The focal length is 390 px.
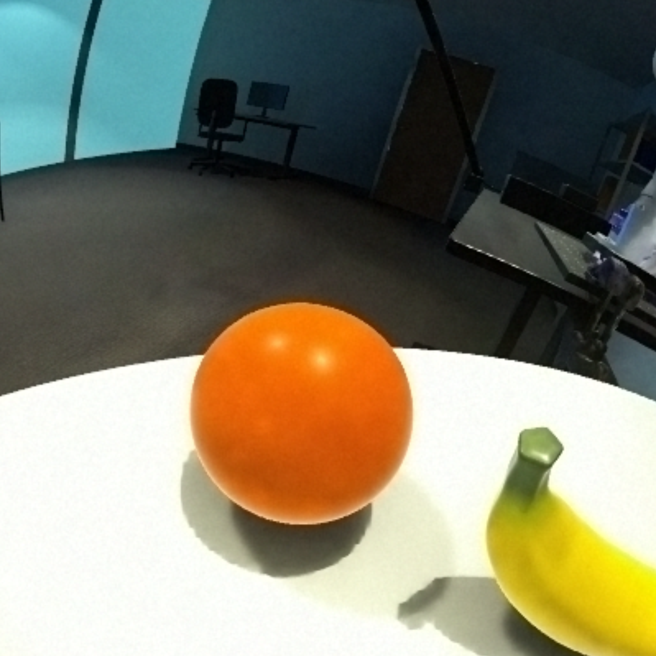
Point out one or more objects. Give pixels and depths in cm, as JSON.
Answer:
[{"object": "orange", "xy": [260, 390], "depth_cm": 9.1}, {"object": "yellow banana", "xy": [531, 559], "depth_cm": 7.4}]

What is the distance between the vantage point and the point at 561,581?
0.071 meters

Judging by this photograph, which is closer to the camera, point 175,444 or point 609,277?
point 175,444

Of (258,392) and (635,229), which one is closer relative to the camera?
(258,392)

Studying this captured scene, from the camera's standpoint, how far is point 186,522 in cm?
11.5

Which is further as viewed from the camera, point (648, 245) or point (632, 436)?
point (648, 245)

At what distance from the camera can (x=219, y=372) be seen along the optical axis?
9.9 cm

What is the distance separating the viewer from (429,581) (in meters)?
0.110

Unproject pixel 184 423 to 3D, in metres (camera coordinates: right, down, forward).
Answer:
(-0.061, 0.039, 0.153)

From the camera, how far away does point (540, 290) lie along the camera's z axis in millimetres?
374

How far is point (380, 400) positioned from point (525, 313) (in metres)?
1.332

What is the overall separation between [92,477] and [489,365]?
0.240 meters

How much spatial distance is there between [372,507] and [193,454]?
73 mm

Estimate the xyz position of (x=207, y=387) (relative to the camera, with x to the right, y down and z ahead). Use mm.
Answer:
(-32, 15, 100)

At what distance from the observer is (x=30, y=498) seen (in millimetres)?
102

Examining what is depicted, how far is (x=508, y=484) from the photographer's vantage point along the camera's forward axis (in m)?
0.078

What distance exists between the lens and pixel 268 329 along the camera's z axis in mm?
102

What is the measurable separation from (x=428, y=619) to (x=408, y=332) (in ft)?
5.929
